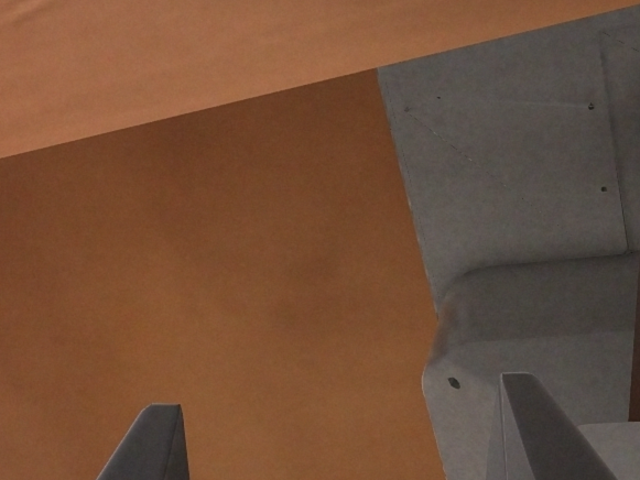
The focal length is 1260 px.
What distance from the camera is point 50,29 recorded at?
0.924 feet

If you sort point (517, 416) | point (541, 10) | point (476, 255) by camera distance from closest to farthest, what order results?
point (517, 416) → point (541, 10) → point (476, 255)

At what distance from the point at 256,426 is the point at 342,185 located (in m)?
0.346

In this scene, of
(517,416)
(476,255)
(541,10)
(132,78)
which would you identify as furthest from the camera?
(476,255)

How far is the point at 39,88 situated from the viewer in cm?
29.1

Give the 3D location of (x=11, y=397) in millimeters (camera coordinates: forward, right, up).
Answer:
(1517, -372, -191)

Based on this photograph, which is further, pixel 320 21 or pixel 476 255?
pixel 476 255

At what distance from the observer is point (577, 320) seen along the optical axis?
87.6 cm

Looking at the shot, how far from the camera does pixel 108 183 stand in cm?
131.7

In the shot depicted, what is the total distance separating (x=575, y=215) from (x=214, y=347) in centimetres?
57.7

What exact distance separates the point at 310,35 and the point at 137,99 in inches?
1.75

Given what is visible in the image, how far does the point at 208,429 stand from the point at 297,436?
108 millimetres

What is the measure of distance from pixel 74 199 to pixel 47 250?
0.262 feet

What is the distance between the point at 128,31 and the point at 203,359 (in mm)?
1152

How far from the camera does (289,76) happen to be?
0.898 ft

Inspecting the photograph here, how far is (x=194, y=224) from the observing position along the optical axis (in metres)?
1.318

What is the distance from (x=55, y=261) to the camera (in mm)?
1389

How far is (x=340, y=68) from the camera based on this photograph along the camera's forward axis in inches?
10.62

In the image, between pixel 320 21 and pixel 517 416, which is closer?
pixel 517 416

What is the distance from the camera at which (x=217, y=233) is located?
4.322ft

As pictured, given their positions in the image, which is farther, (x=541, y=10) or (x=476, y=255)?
(x=476, y=255)

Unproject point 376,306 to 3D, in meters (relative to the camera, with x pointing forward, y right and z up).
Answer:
(1.317, 0.059, -0.069)

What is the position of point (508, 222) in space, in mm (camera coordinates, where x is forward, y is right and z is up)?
(946, 141, 13)
